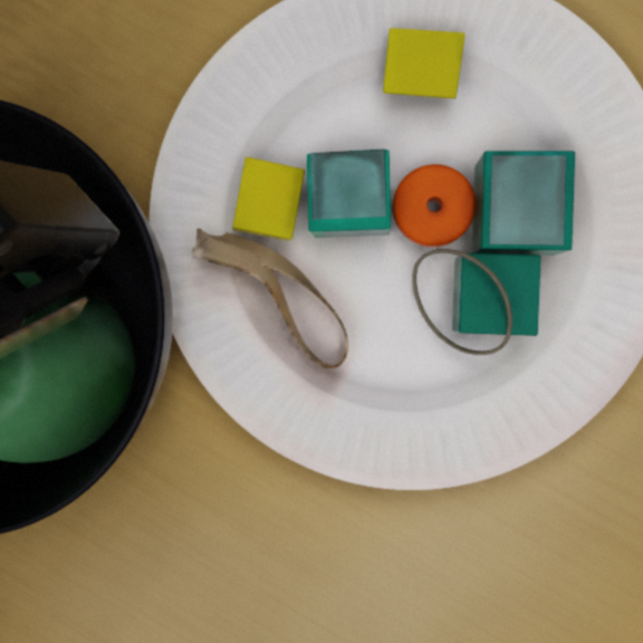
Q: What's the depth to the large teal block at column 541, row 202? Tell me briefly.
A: Roughly 265 mm from the viewpoint.
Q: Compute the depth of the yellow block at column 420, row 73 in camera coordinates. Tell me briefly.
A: 276 mm.
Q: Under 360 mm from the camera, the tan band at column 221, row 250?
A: yes
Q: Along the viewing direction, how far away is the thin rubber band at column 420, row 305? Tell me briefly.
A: 294 mm from the camera.
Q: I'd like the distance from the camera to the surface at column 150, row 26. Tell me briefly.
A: 308 mm or so.
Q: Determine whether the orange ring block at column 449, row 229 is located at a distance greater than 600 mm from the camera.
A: no
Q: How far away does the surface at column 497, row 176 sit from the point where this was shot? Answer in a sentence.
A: I'd say 266 mm.
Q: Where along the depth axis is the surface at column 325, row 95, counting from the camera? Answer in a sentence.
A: The surface at column 325, row 95 sits about 298 mm away.
